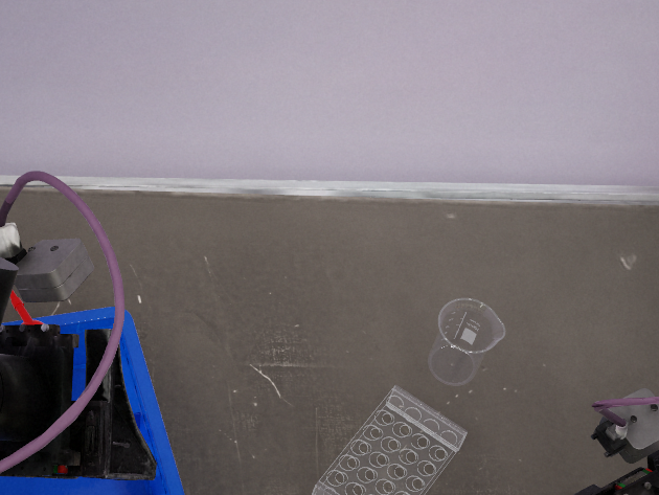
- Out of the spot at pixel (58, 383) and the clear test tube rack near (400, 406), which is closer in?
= spot at pixel (58, 383)
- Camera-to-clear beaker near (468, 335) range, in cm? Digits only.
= 186
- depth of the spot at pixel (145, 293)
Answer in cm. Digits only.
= 185
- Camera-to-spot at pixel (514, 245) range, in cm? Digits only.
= 196
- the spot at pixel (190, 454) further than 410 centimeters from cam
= no
